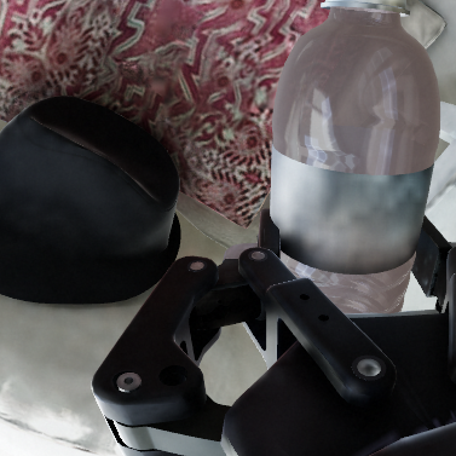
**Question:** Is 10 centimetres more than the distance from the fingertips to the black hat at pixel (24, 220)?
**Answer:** nope

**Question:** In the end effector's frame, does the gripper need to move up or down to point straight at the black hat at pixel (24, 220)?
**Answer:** down

